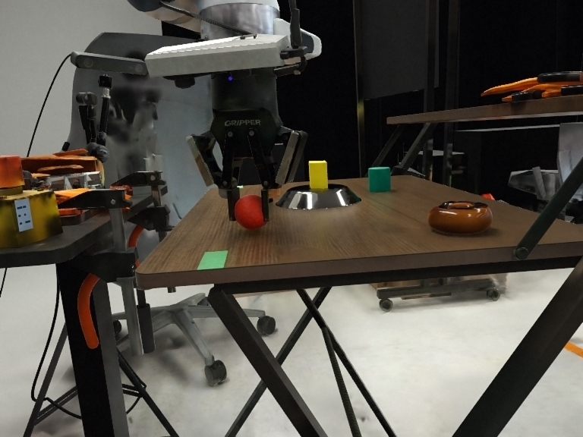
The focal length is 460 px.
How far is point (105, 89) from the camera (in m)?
1.083
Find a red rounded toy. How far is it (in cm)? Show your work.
Pixel: (245, 207)
Opposite edges: (244, 195), (254, 229)
Apparent size = √((254 - 244)² + (229 - 195)²) = 35 px
Actual size ≈ 4.2 cm
Distance = focal length · actual size / apparent size = 460 · 4.2 / 35 = 55.2 cm
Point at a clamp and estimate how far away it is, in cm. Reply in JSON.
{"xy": [103, 266], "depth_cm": 65.3}
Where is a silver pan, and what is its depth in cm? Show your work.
Pixel: (288, 201)
Opposite edges: (281, 198), (355, 195)
Apparent size = √((355 - 281)² + (198 - 195)²) = 74 px
Actual size ≈ 11.7 cm
Distance = focal length · actual size / apparent size = 460 · 11.7 / 74 = 72.7 cm
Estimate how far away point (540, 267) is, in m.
0.434
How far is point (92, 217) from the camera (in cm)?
69.0
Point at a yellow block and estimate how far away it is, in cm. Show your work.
Pixel: (314, 170)
Opposite edges: (318, 160), (318, 188)
Apparent size = 188 - 160 = 28 px
Actual size ≈ 4.3 cm
Distance = focal length · actual size / apparent size = 460 · 4.3 / 28 = 70.6 cm
